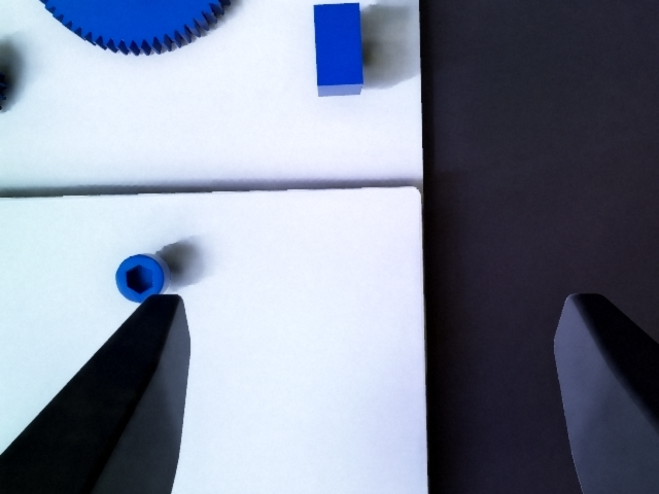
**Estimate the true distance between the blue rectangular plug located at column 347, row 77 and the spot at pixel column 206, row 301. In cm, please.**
7.2

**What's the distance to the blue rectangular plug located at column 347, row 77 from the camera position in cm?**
18.2

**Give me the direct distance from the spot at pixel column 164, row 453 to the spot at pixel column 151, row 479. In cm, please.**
0.4

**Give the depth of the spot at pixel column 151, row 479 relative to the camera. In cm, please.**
7.9

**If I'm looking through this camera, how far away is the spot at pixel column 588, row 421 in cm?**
8.3

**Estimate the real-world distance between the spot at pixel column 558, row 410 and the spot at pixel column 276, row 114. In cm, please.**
12.5

